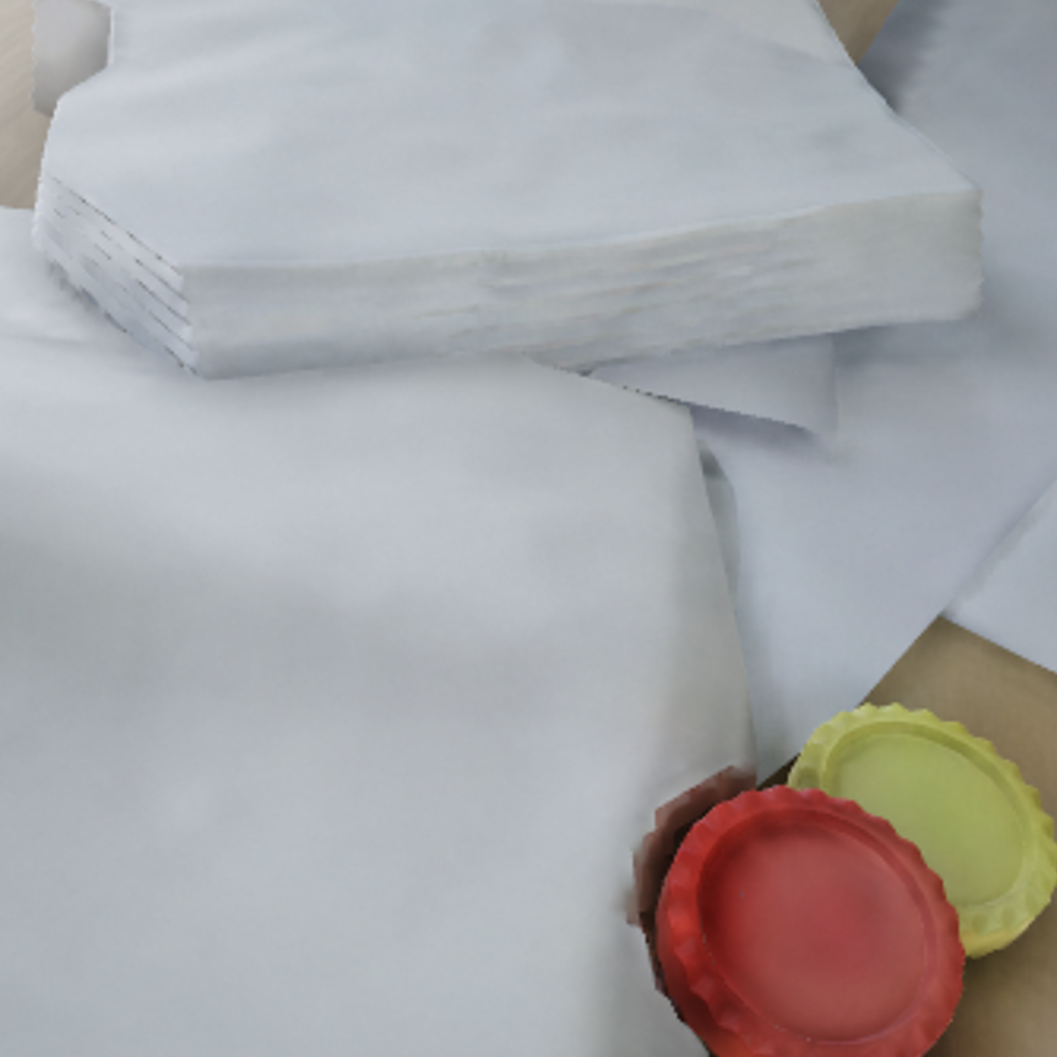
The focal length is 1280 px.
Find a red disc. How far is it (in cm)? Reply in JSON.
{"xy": [859, 903], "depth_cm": 14.0}
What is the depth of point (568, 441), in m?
0.187
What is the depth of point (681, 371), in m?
0.211
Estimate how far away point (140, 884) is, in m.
0.129
